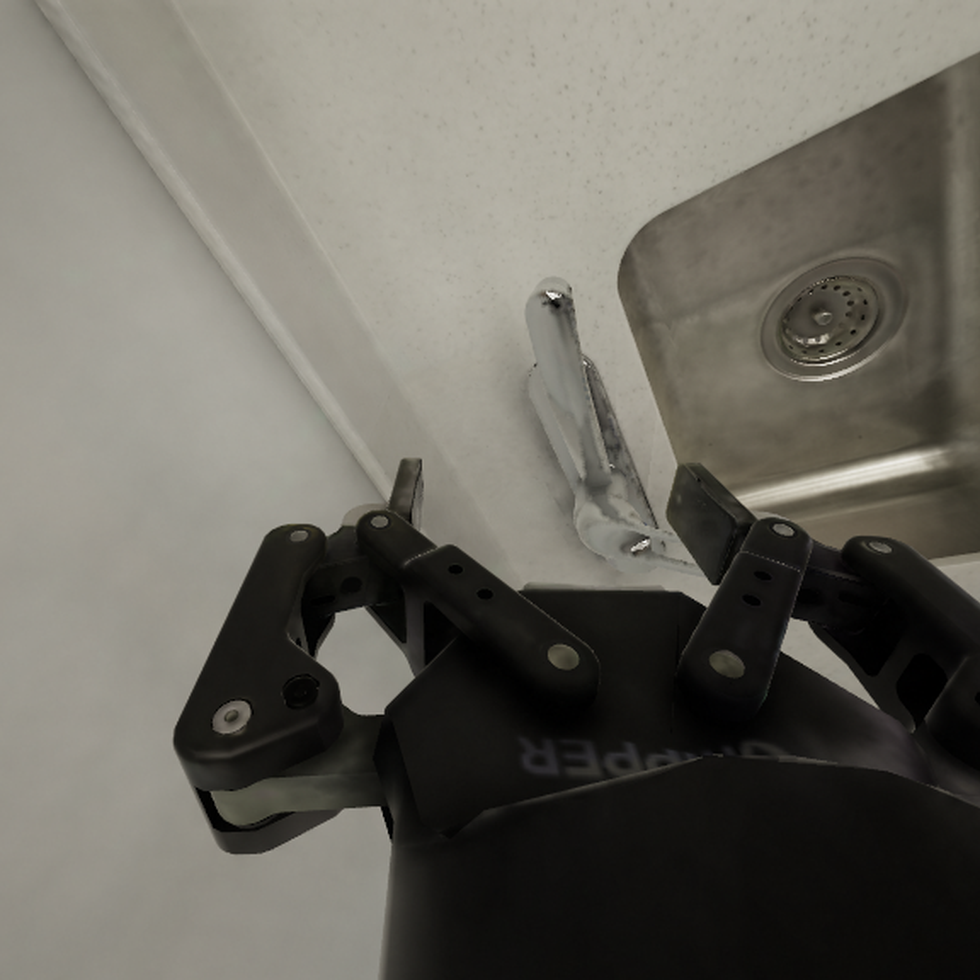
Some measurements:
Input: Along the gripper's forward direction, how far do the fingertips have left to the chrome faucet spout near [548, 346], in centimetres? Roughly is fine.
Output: 11 centimetres.
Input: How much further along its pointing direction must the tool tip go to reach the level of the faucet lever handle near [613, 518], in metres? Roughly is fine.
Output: 0.16 metres.
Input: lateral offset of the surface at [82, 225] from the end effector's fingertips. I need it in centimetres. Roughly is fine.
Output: Left: 22 centimetres.
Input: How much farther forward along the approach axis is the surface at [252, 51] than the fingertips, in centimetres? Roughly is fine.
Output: 28 centimetres.
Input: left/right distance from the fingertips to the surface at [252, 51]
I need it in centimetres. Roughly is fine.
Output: Left: 17 centimetres.
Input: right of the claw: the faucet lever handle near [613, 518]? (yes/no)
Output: Yes.
